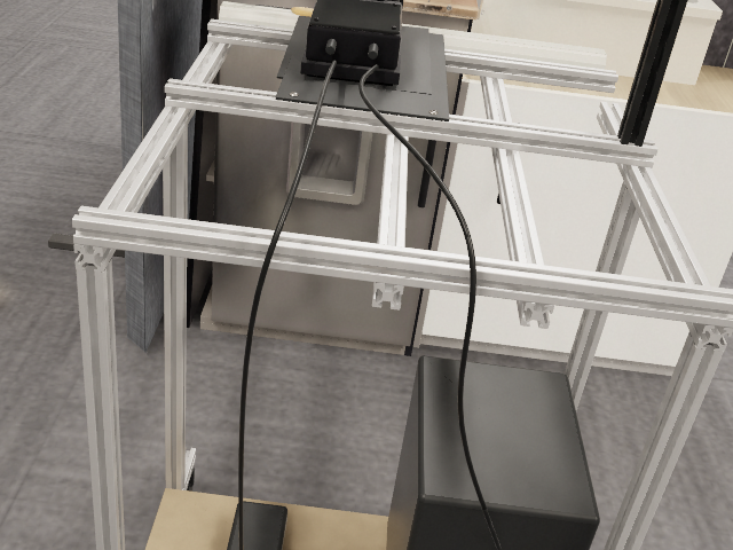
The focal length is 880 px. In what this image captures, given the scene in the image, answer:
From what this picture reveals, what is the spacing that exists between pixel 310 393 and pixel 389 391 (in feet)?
0.422

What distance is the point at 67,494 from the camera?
1160 millimetres

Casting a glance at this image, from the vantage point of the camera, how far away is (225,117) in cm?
127.0

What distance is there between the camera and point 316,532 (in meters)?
1.047

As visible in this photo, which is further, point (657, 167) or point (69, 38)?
point (69, 38)

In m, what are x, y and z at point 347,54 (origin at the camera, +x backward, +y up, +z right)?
(-0.844, 0.212, -0.018)

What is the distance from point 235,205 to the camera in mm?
1347

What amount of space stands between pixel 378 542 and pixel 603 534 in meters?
0.357

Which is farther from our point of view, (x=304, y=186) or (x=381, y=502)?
(x=304, y=186)

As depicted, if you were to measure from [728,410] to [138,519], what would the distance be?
0.969 m

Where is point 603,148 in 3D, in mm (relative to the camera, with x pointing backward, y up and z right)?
(-820, 117, 219)

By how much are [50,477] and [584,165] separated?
88.3 cm

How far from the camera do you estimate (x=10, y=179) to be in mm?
1852

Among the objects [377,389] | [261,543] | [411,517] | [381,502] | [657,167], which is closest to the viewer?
[411,517]

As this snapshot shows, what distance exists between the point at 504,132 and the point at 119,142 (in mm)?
1441

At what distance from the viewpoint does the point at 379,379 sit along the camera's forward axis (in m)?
1.438

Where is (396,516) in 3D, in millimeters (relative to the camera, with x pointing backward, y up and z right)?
(-948, -260, 33)

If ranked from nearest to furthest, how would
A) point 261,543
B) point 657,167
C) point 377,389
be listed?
point 261,543
point 657,167
point 377,389

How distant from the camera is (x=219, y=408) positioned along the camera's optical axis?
133.5 centimetres

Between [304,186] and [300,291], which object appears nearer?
[304,186]

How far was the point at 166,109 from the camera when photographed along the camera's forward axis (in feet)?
2.671

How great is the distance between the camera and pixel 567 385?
0.915 m

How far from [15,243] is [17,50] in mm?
1056
